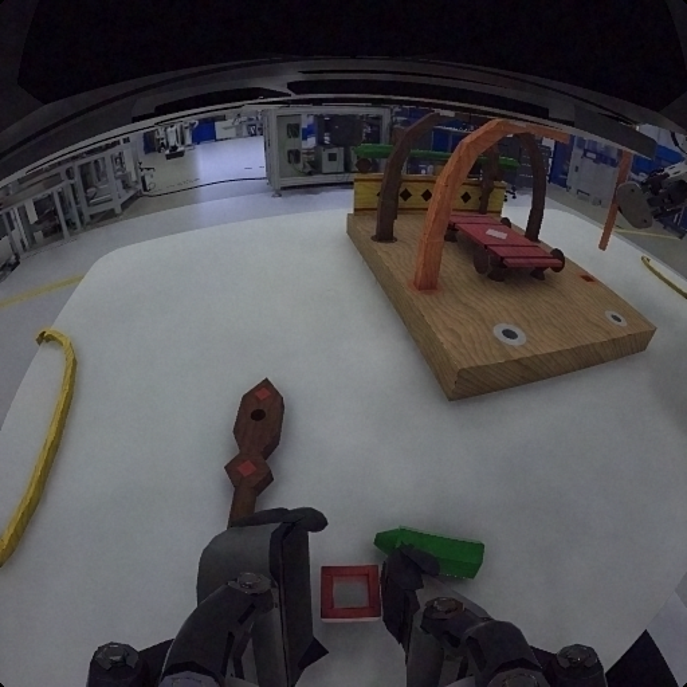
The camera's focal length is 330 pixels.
depth check: the curved rod located at [58, 428] vs the dark arch located at [396, 165], which is farther
Answer in a sentence. Of the curved rod located at [58, 428] and the dark arch located at [396, 165], the one with the larger depth is the dark arch.
From the camera, how far is the post located at [265, 405]? Answer in a sentence. Relative to the camera, the post located at [265, 405] sits at a depth of 17.9 cm.
closer to camera: the red hollow block located at [345, 576] or the point at [659, 329]? Answer in a sentence. Comparing how far the red hollow block located at [345, 576] and the point at [659, 329] are from the camera, the nearer is the red hollow block located at [345, 576].
Which is further into the scene, the curved orange beam located at [446, 179] or the point at [117, 640]? Answer in a sentence. Of the curved orange beam located at [446, 179] and the point at [117, 640], the one sitting further away is the curved orange beam located at [446, 179].
Between the point at [321, 420] and the point at [407, 521], which is at greater depth? Answer in a sentence. For the point at [321, 420] versus the point at [407, 521], the deeper object is the point at [321, 420].
